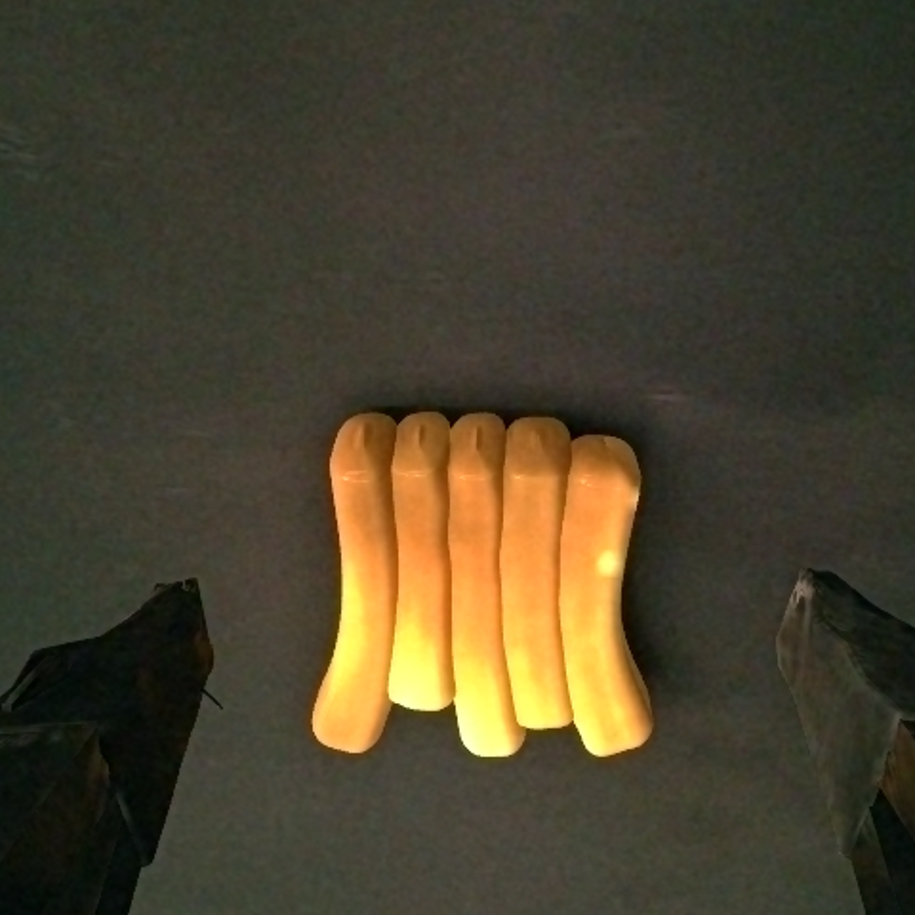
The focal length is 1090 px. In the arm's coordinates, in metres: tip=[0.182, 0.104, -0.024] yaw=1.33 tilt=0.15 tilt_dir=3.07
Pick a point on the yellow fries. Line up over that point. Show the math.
Yellow fries: pixel (498, 544)
Where the gripper would land: (504, 492)
Offset right in the picture: about -0.001 m
Offset up in the picture: about -0.009 m
Picture right, in the arm's axes = (cos(yaw), sin(yaw)) = (cos(1.33), sin(1.33)) = (0.238, 0.971)
Picture up, in the arm's axes = (-sin(yaw), cos(yaw)) = (-0.971, 0.238)
Move = offset right * picture right + offset up * picture up = -0.001 * (0.238, 0.971) + (-0.009) * (-0.971, 0.238) = (0.009, -0.003) m
Target = tip + move = (0.182, 0.104) + (0.009, -0.003) = (0.191, 0.101) m
Distance to move = sqrt(0.009^2 + (-0.003)^2) = 0.009 m
Lined up already (within 0.02 m)? 0.009 < 0.02, so yes
